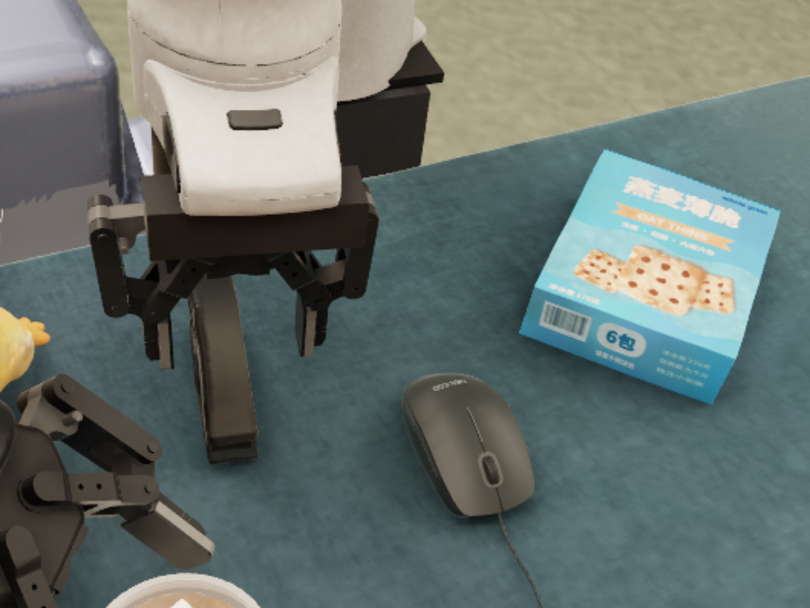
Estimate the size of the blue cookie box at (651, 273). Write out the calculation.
Real span ≈ 13.4 cm
Endpoints: (557, 240), (749, 309)
Span in the image = sqrt((749 - 557)^2 + (309 - 240)^2) = 204 px
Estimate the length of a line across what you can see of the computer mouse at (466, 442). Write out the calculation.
Real span ≈ 6.2 cm
Endpoints: (419, 461), (517, 422)
Span in the image = sqrt((517 - 419)^2 + (461 - 422)^2) = 105 px
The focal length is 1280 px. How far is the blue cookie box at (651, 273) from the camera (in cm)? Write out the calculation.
Depth = focal length * real span / span in the image = 1280 * 13.4 / 204 = 84.1 cm
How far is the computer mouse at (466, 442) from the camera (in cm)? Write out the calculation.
Depth = focal length * real span / span in the image = 1280 * 6.2 / 105 = 75.6 cm
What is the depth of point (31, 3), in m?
0.956
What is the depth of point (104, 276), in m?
0.615
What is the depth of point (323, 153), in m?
0.519
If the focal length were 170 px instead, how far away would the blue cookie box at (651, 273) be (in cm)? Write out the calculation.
Depth = focal length * real span / span in the image = 170 * 13.4 / 204 = 11.2 cm
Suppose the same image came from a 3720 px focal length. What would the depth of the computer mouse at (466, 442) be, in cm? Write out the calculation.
Depth = focal length * real span / span in the image = 3720 * 6.2 / 105 = 219.7 cm
